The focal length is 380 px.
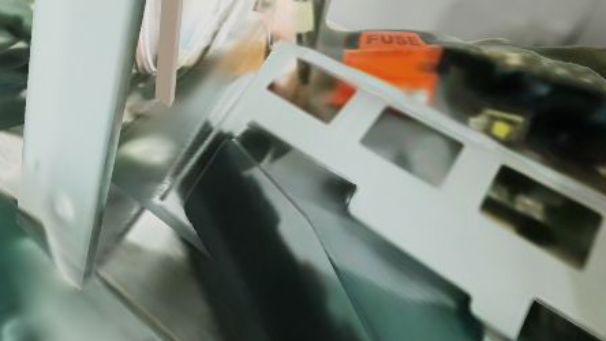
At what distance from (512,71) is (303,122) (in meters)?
0.12

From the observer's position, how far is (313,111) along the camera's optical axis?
23.3cm

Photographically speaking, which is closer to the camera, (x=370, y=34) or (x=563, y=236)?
(x=563, y=236)

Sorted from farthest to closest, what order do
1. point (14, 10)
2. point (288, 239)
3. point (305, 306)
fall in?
1. point (14, 10)
2. point (288, 239)
3. point (305, 306)

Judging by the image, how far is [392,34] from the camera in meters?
0.26

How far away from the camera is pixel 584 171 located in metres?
0.20

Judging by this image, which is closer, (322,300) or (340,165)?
(322,300)

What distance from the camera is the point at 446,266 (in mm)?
181

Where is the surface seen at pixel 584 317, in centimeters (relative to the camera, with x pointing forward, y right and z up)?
(16.9, 12.3, -6.3)

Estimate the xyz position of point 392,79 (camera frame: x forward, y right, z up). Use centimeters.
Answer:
(22.2, 5.3, 5.4)

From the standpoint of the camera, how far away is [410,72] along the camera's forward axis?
222mm

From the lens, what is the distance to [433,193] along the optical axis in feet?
0.66

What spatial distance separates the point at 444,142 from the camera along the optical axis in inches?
8.50

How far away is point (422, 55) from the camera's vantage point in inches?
8.93

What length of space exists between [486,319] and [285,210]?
0.326ft

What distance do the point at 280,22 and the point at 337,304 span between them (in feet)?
0.70

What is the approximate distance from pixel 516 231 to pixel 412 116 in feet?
0.27
